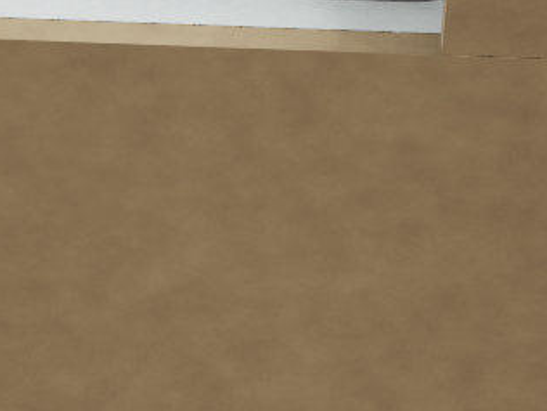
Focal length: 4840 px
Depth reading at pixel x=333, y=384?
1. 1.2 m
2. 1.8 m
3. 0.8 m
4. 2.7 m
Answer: 2. 1.8 m
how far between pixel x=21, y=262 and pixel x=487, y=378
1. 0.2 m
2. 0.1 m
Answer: 1. 0.2 m
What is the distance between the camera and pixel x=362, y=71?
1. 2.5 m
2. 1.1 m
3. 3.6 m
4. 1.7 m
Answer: 4. 1.7 m
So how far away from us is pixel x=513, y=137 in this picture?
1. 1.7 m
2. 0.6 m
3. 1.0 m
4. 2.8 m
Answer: 1. 1.7 m
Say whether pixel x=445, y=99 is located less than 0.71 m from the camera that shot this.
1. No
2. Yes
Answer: 1. No
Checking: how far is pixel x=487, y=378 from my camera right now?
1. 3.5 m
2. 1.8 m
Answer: 2. 1.8 m
